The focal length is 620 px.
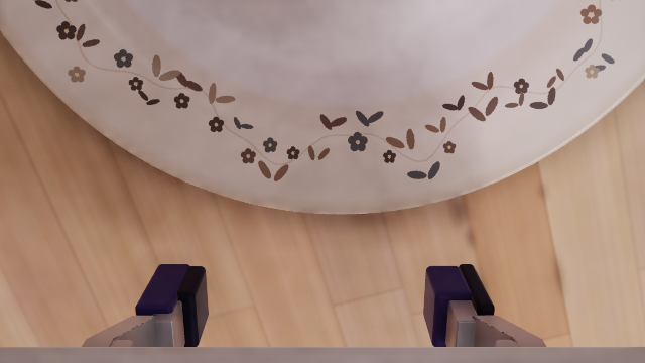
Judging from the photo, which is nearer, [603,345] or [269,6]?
[269,6]

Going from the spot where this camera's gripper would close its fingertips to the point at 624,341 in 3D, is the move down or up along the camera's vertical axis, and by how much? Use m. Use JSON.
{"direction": "down", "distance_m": 0.032}

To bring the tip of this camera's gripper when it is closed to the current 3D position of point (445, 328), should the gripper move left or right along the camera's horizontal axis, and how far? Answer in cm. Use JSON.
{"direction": "right", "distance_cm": 4.3}

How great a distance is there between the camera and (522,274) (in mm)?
266

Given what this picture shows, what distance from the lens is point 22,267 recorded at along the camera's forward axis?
265 mm

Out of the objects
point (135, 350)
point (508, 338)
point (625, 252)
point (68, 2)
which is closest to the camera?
point (135, 350)

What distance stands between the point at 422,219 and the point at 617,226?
0.269ft

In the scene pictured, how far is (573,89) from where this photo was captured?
0.717 ft

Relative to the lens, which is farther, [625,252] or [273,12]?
[625,252]

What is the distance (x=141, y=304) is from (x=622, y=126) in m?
0.19

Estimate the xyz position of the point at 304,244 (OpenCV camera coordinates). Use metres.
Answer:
(-0.007, 0.027, 0.262)

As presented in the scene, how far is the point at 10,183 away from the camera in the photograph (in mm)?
253

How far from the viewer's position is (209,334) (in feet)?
0.90

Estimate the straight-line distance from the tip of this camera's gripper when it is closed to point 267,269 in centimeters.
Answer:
4.7

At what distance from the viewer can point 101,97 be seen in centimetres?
21.9

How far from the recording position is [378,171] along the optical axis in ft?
0.75

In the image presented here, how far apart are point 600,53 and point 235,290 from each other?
172 mm

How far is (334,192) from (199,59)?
0.07 metres

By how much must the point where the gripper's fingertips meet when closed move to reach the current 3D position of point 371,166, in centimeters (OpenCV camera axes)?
(2.1, -4.5, 0.5)

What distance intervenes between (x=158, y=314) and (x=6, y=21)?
112 mm

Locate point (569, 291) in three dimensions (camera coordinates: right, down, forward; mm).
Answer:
(108, 48, 268)

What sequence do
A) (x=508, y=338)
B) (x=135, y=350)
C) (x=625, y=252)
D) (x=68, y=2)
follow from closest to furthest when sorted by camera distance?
(x=135, y=350)
(x=508, y=338)
(x=68, y=2)
(x=625, y=252)

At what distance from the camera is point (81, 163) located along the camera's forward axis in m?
0.25

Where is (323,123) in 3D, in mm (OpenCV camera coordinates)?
(0, -21, 228)

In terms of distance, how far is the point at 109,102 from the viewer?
0.22m

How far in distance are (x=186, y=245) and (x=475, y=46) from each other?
0.14m

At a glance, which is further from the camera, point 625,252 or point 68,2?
point 625,252
